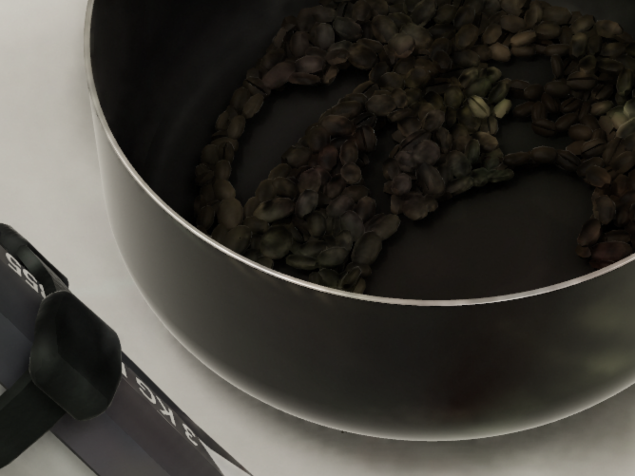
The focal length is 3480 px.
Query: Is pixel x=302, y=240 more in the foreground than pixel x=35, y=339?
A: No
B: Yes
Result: A
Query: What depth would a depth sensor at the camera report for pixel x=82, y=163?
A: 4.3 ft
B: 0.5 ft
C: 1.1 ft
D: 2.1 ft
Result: A
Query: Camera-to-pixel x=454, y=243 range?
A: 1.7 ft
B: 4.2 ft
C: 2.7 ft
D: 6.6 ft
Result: B
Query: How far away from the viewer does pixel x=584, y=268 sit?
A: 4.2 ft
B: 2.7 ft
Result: A
